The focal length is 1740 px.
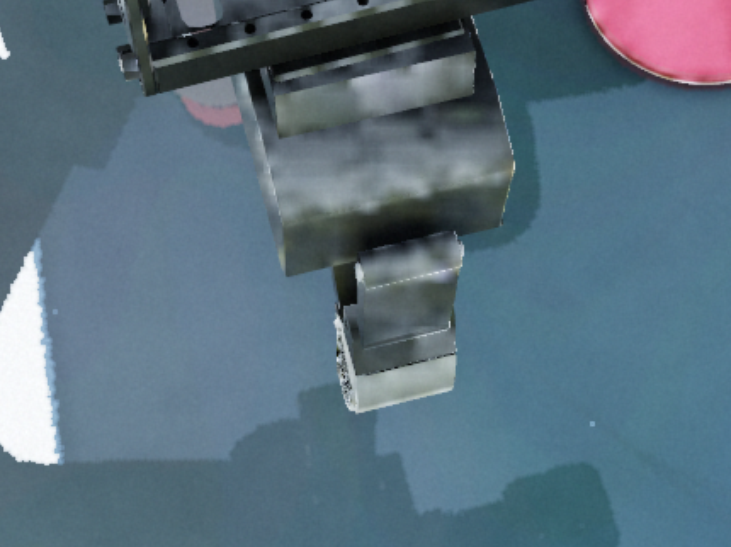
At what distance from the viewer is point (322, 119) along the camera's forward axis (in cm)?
37.6

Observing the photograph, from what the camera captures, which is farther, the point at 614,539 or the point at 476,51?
the point at 614,539

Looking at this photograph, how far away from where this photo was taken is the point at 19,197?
24.57 inches

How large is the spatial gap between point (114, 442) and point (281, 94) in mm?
249

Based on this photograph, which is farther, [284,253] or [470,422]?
[470,422]

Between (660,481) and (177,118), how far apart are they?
0.218 metres

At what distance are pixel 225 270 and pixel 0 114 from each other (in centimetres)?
10.5

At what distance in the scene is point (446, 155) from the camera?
0.381 m

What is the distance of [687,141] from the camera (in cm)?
63.4

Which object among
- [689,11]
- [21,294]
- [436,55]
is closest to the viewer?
[436,55]

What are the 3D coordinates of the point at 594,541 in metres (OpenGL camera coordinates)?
(0.075, -0.088, -0.570)

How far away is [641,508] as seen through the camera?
1.886ft

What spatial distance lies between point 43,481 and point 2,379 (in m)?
0.040

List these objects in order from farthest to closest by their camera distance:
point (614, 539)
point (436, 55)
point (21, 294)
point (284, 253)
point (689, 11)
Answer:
point (689, 11) → point (21, 294) → point (614, 539) → point (284, 253) → point (436, 55)

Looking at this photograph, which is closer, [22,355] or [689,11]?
[22,355]

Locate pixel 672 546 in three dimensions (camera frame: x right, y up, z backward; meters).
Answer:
(0.101, -0.090, -0.569)

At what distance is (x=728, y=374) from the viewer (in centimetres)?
59.5

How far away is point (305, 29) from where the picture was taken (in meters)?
0.356

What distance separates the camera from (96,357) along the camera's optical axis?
0.598 meters

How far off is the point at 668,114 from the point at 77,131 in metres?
0.217

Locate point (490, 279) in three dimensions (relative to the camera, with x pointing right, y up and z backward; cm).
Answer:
(4.4, -0.2, -61.0)

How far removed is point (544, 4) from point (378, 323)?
27.1 centimetres

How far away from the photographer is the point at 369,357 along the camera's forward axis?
446 mm
